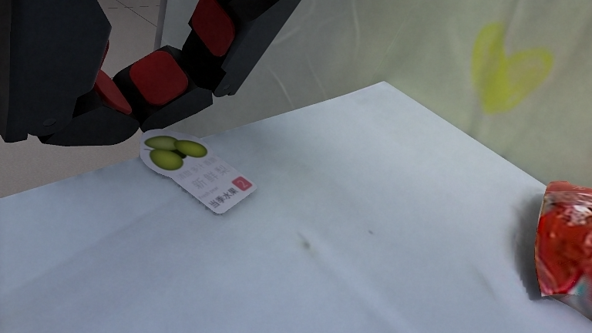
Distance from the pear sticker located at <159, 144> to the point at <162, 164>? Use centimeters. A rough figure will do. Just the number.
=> 2
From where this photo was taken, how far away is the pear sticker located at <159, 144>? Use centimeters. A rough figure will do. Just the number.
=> 23
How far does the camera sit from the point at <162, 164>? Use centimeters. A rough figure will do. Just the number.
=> 22
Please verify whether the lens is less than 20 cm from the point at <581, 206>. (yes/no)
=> no
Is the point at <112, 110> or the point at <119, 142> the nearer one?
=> point at <112, 110>
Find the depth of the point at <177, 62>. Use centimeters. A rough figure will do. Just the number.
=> 25
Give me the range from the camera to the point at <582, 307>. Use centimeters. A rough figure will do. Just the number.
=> 25
